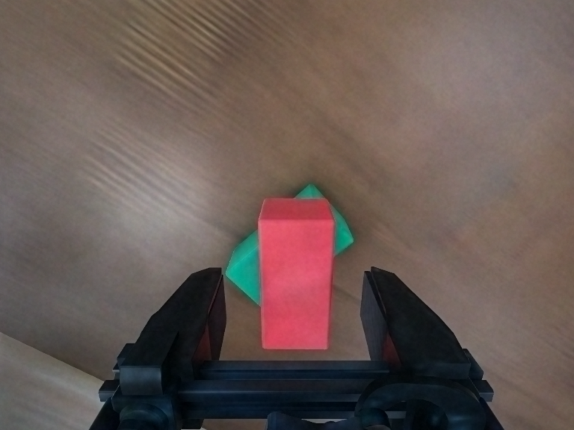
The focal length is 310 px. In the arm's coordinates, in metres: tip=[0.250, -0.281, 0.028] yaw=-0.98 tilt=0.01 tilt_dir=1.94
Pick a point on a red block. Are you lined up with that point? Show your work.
Red block: at (303, 305)
Going straight down, the gripper lands at: (293, 288)
Error right in the picture ~ 0.004 m
Error up in the picture ~ -0.008 m
Picture right, in the arm's axes = (cos(yaw), sin(yaw)) = (cos(-0.98), sin(-0.98)) = (0.557, -0.830)
Picture up, in the arm's axes = (-sin(yaw), cos(yaw)) = (0.830, 0.557)
Move = error right * picture right + error up * picture up = 0.004 * (0.557, -0.830) + (-0.008) * (0.830, 0.557) = (-0.004, -0.008) m
Target = tip + move = (0.250, -0.281) + (-0.004, -0.008) = (0.246, -0.289) m
Length of the move = sqrt((-0.004)**2 + (-0.008)**2) = 0.009 m
Lined up (within 0.02 m)? 0.009 < 0.02, so yes
